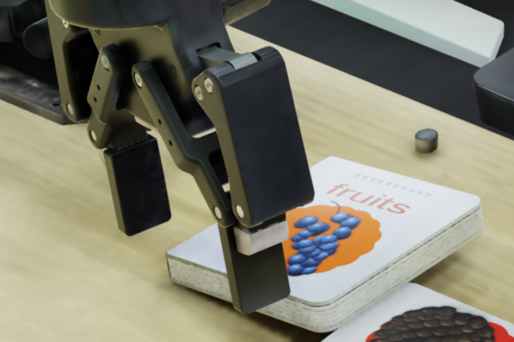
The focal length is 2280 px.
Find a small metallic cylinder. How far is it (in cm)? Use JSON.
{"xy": [431, 143], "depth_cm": 99.5}
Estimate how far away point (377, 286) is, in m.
0.879
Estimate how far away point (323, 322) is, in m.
0.864
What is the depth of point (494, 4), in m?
2.713
